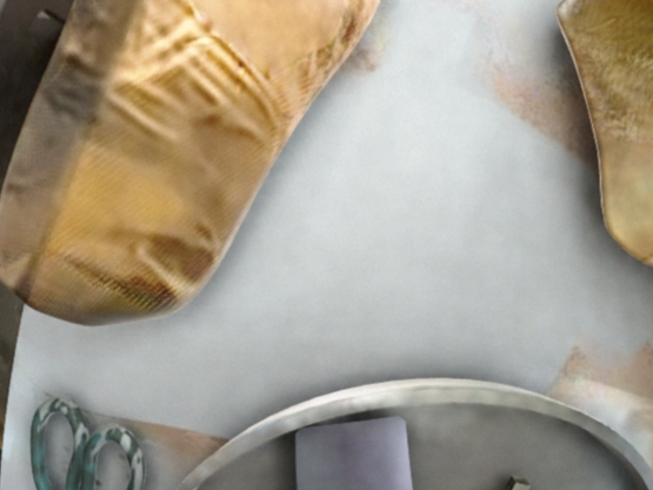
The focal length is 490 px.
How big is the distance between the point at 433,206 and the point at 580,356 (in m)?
0.092

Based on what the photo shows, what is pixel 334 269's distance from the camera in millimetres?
191

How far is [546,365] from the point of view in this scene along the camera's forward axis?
187 millimetres

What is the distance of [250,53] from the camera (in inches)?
5.33

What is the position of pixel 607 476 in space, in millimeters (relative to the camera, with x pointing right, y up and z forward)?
(122, -108, 179)

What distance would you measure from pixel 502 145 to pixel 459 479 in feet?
0.454

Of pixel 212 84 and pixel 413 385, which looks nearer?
pixel 212 84

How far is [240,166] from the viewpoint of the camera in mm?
159

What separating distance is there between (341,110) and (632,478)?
20.7cm

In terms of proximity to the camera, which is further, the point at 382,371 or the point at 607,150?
the point at 382,371

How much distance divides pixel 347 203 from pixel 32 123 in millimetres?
118

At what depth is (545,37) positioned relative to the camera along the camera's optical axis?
7.12 inches

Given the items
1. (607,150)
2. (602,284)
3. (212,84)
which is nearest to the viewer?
(212,84)

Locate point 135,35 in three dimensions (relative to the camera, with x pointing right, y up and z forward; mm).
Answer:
(-48, 50, 107)

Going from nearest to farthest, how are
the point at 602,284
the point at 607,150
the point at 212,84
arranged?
the point at 212,84 → the point at 607,150 → the point at 602,284

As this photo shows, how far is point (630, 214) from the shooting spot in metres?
0.156

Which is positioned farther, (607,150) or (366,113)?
(366,113)

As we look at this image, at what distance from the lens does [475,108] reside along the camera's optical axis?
0.185 meters

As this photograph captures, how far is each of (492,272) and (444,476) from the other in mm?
86

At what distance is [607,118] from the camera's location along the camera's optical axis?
0.511 feet

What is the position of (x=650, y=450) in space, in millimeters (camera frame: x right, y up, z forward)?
(150, -104, 186)

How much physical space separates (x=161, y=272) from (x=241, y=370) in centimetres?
6.2

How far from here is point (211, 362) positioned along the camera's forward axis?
19.6 centimetres
